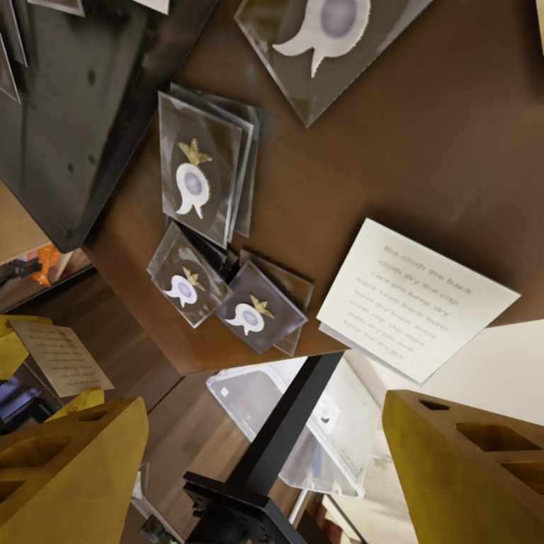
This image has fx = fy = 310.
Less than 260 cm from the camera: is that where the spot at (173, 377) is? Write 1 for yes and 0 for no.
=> 1
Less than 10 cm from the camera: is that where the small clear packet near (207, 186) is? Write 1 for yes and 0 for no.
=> 0
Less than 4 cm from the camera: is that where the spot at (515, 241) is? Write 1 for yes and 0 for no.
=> 0
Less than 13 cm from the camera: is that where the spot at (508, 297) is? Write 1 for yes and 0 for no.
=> 1
